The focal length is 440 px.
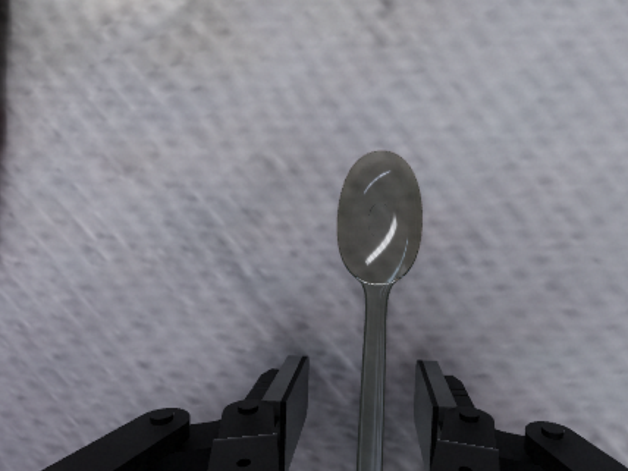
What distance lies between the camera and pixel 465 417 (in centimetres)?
10.2

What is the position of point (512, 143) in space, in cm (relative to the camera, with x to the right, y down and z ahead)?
(7.2, -3.2, 14.5)

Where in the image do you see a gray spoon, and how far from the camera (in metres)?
(383,206), 0.153 metres

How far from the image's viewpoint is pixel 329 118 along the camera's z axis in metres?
0.155

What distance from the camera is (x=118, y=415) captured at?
6.99 inches

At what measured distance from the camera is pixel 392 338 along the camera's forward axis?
158 mm

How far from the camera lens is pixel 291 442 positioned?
0.128 metres

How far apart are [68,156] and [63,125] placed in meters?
0.011

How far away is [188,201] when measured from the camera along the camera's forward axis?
16.6 centimetres

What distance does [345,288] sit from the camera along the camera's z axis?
0.159 meters

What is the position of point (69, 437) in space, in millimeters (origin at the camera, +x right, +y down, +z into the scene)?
(-86, 75, 181)

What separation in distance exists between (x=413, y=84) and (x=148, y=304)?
12.3 cm

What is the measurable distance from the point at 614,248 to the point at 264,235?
12.5 centimetres

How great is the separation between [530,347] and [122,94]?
0.558 ft

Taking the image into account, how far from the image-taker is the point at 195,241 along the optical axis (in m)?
0.167
